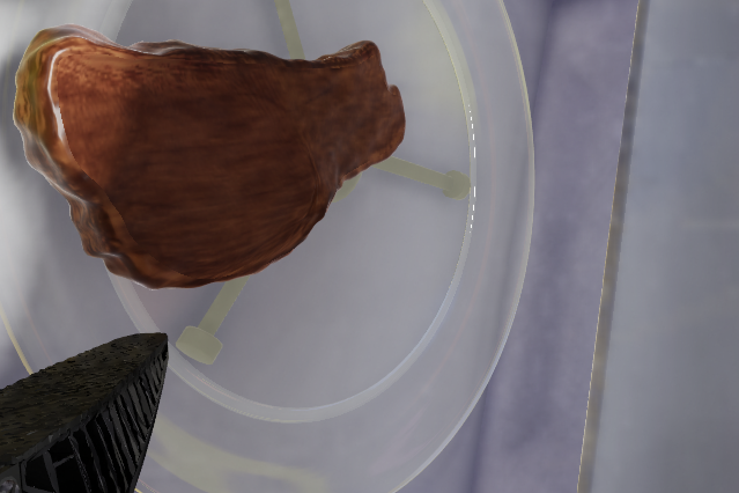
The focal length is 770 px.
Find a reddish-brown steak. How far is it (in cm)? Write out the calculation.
Pixel: (231, 205)
Endpoints: (199, 286), (213, 47)
Size in pixels = √((213 - 199)² + (286 - 47)²) = 239 px
True size ≈ 6.3 cm
Distance = focal length · true size / size in pixels = 770 · 6.3 / 239 = 20.3 cm
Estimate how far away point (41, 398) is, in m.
0.145
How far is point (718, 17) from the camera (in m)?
0.070
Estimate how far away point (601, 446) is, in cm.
6.2
